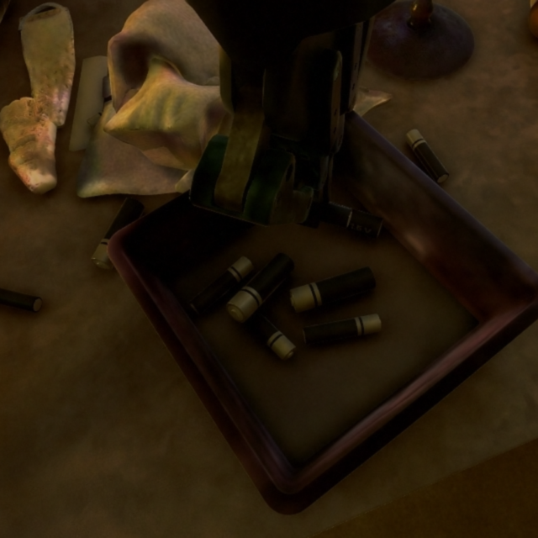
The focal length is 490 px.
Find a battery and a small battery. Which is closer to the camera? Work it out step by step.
Battery: pixel (233, 276), depth ≈ 29.5 cm
Small battery: pixel (339, 217), depth ≈ 24.1 cm
Comparison: 24.1 < 29.5
Closer to the camera: small battery
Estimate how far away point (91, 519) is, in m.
0.253
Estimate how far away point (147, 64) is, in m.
0.310
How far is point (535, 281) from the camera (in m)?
0.245
